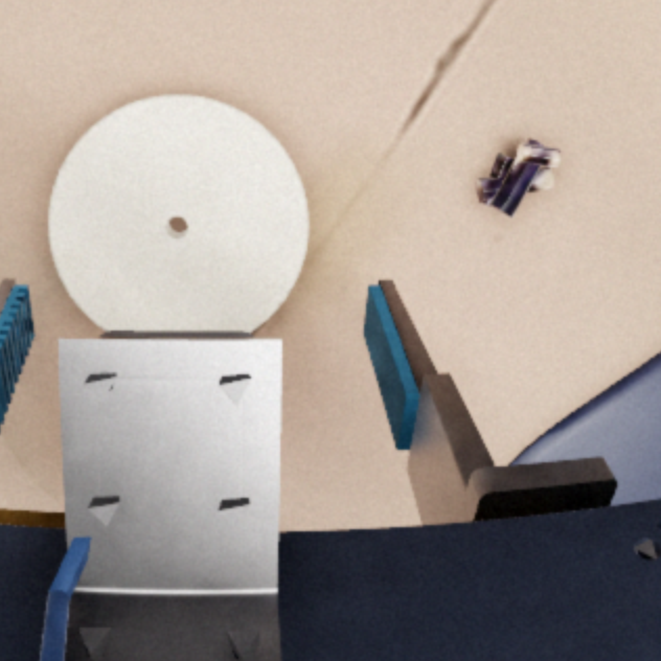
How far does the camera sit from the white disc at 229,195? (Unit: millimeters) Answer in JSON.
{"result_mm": 291}
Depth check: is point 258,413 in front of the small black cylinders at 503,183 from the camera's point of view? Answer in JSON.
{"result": true}
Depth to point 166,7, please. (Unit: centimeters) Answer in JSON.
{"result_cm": 28.4}
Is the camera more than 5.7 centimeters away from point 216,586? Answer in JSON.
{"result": true}
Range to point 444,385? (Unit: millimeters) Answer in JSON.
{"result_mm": 157}
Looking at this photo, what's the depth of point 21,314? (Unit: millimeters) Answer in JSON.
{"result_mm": 184}
